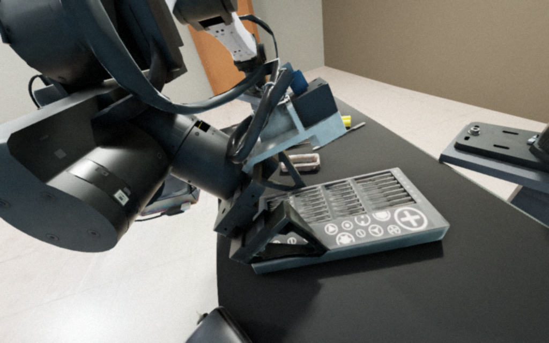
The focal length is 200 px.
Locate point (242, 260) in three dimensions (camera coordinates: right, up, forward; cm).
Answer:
(-2.7, -7.3, 16.8)

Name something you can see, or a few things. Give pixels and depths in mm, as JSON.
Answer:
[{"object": "black usb cable", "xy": [175, 209], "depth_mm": 315}]

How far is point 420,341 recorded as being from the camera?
0.510 feet

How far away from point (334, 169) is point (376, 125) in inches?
5.89

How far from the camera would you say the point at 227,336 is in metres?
0.156

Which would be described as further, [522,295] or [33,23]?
[522,295]

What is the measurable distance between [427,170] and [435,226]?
11.8 cm

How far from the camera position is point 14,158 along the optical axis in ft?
0.252

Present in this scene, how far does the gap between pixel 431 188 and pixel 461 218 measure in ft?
0.157

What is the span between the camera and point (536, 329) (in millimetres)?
148

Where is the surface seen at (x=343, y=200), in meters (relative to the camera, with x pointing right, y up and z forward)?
(0.083, -0.035, 0.246)

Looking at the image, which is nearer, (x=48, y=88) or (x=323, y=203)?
(x=323, y=203)

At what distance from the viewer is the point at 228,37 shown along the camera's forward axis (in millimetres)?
403

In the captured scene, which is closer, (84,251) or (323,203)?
(84,251)

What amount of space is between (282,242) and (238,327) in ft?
0.267

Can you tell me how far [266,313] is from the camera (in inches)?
7.48

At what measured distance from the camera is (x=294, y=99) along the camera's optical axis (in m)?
0.154

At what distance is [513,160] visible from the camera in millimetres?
246
